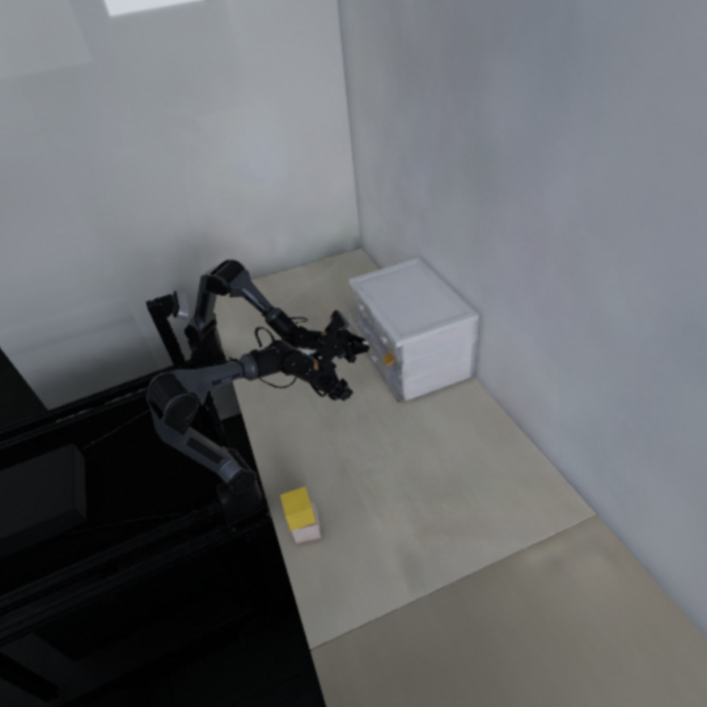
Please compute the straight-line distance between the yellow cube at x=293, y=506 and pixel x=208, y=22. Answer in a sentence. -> The segment joining the yellow cube at x=293, y=506 and pixel x=208, y=22 has a length of 5ft.
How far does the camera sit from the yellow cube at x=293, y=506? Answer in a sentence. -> Relative to the camera, the yellow cube at x=293, y=506 sits at a depth of 4ft.
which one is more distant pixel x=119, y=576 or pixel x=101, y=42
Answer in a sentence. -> In terms of distance to the camera, between pixel x=119, y=576 and pixel x=101, y=42 the larger belongs to pixel x=101, y=42.
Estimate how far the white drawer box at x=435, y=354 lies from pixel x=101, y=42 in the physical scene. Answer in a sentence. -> The straight-line distance between pixel x=101, y=42 and the white drawer box at x=435, y=354 is 4ft.
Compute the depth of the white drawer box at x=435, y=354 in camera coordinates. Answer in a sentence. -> The estimated depth of the white drawer box at x=435, y=354 from the camera is 4ft.
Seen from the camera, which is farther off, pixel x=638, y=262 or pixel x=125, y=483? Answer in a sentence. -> Depth comparison of pixel x=638, y=262 and pixel x=125, y=483: the farther is pixel x=125, y=483.
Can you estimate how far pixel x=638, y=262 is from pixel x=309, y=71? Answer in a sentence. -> The distance separating pixel x=309, y=71 and pixel x=638, y=262 is roughly 4ft.
